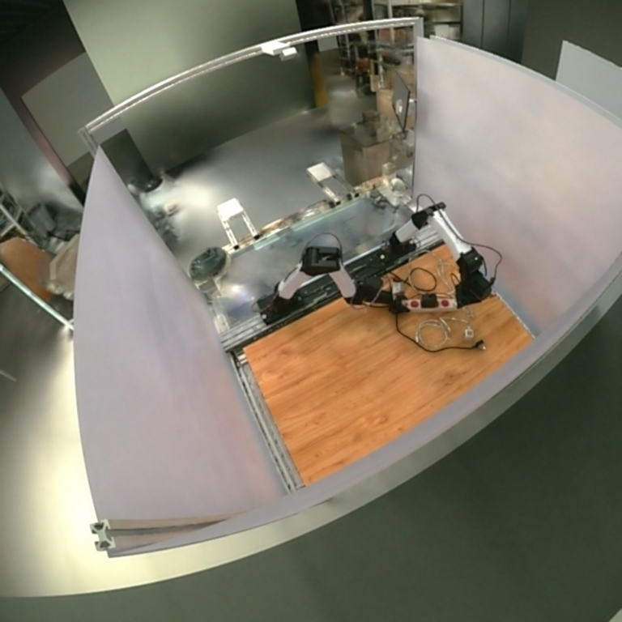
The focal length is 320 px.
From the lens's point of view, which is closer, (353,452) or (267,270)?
(353,452)

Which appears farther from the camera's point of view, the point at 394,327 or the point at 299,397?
the point at 394,327

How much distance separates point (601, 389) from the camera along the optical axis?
158.2 cm

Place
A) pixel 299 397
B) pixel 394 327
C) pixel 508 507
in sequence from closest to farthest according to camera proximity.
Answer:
pixel 299 397 < pixel 394 327 < pixel 508 507

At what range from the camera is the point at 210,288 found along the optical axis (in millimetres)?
1503

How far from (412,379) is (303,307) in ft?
1.857

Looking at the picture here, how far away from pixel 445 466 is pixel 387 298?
44.31 inches

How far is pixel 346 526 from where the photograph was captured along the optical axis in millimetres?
1540

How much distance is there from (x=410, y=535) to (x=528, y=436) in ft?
3.079

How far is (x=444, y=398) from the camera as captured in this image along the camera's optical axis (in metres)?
1.119

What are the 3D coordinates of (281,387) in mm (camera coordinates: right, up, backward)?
(-117, -304, -1255)

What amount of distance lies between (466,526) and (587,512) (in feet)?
2.892

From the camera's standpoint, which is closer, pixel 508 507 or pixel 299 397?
pixel 299 397

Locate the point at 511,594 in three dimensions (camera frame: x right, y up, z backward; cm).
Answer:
(116.3, -164.7, -109.0)

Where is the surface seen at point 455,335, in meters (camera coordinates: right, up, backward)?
(0.596, -0.102, -1.240)

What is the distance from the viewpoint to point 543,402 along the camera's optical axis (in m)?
1.665

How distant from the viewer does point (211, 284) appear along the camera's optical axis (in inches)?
59.66

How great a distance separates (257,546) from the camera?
1535 millimetres

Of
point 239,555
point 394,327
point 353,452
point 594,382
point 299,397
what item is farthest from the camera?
point 594,382

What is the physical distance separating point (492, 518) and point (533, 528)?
30.5cm

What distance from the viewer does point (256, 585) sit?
4.591ft

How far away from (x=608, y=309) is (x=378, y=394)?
2.308 m

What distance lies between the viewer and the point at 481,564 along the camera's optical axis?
4.117ft
